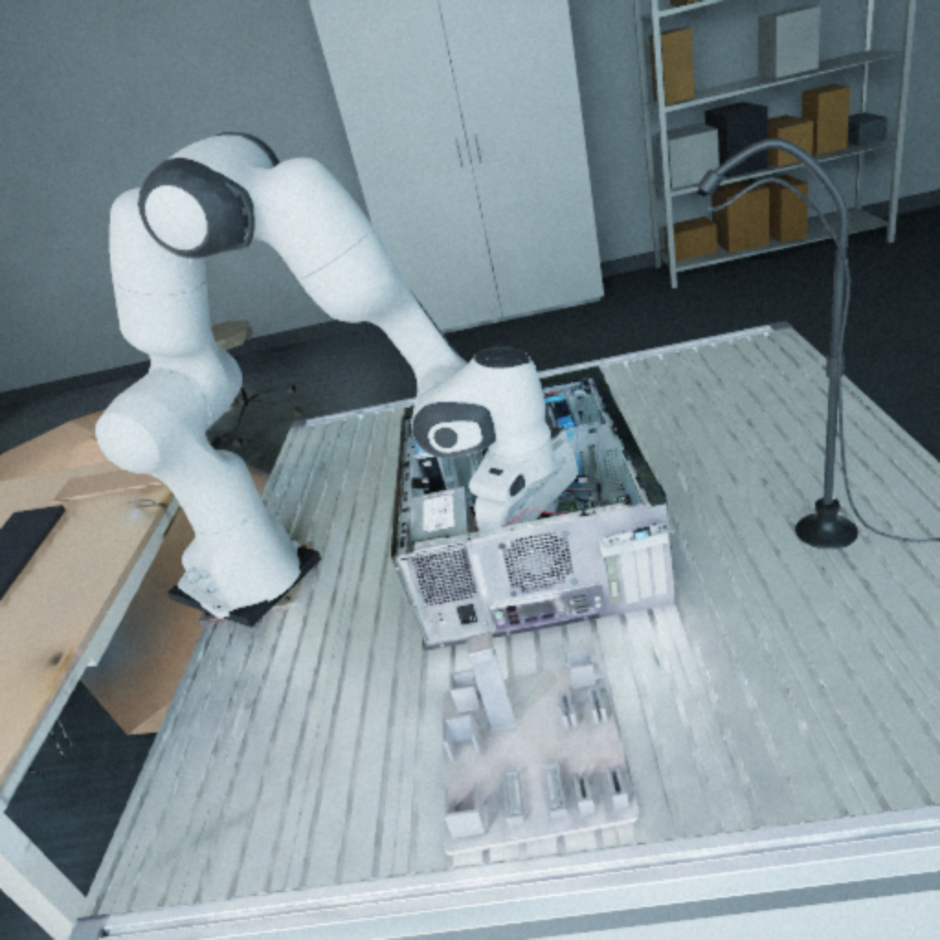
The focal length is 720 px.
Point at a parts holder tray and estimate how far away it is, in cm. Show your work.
Location: (516, 770)
Edge pixels: (442, 748), (612, 718)
Size in the image = √((612 - 442)² + (748 - 718)²) = 173 px
True size ≈ 20.2 cm
Distance from the camera = focal length × true size / size in the image = 720 × 20.2 / 173 = 84.1 cm
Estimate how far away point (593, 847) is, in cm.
73.5
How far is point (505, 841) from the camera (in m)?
0.753
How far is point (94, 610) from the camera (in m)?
1.368
